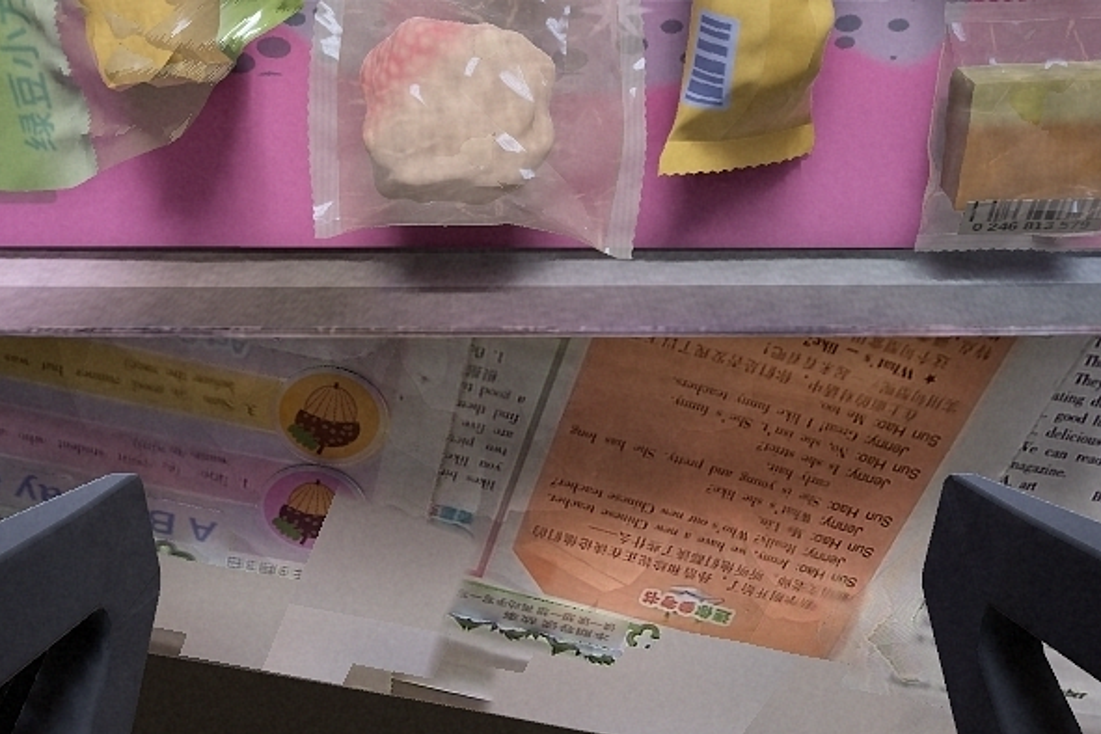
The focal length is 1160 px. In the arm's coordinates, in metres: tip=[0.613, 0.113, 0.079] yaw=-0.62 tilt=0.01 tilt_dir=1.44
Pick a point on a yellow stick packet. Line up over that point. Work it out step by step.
Yellow stick packet: pixel (759, 97)
Spot straight below the gripper: (530, 164)
Offset right in the picture ≈ 0.044 m
Offset up in the picture ≈ 0.009 m
Picture right, in the arm's axes = (cos(yaw), sin(yaw)) = (cos(-0.62), sin(-0.62)) = (0.814, -0.581)
Picture up, in the arm's axes = (-sin(yaw), cos(yaw)) = (0.581, 0.814)
Move = offset right × picture right + offset up × picture up = 0.044 × (0.814, -0.581) + 0.009 × (0.581, 0.814) = (0.041, -0.018) m
Target = tip + move = (0.613, 0.113) + (0.041, -0.018) = (0.654, 0.095) m
Length of the move = √(0.041² + (-0.018)²) = 0.045 m
Lined up to begin with (within 0.02 m)? 0.045 ≥ 0.02, so no
